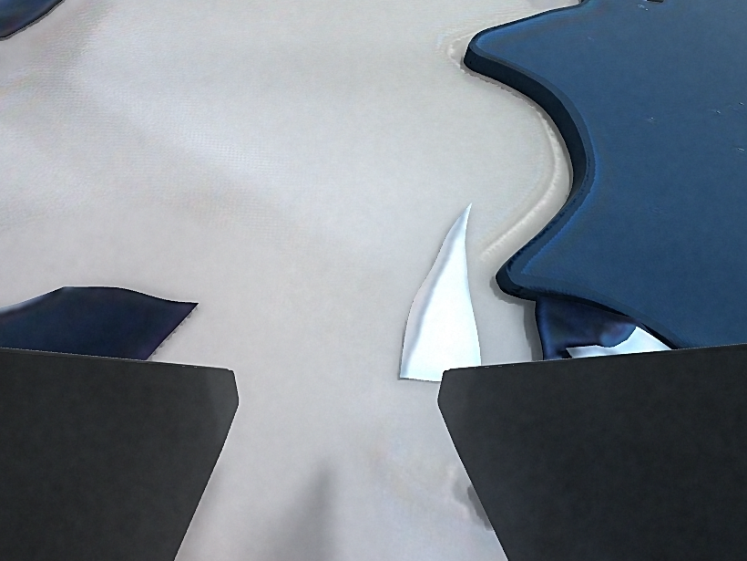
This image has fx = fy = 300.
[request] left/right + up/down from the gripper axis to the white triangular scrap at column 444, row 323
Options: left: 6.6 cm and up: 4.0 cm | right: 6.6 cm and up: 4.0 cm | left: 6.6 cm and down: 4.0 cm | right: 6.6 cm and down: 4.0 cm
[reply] right: 6.6 cm and down: 4.0 cm
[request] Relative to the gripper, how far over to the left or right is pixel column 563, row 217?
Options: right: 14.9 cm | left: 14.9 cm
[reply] right: 14.9 cm
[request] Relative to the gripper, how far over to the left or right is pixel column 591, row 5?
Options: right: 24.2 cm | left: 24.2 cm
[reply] right: 24.2 cm
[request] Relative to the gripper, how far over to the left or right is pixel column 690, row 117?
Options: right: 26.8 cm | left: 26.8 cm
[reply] right: 26.8 cm
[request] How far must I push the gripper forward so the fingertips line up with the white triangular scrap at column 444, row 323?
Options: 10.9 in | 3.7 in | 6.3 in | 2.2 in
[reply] 3.7 in
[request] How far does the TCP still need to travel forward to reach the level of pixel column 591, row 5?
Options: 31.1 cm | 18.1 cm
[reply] 31.1 cm
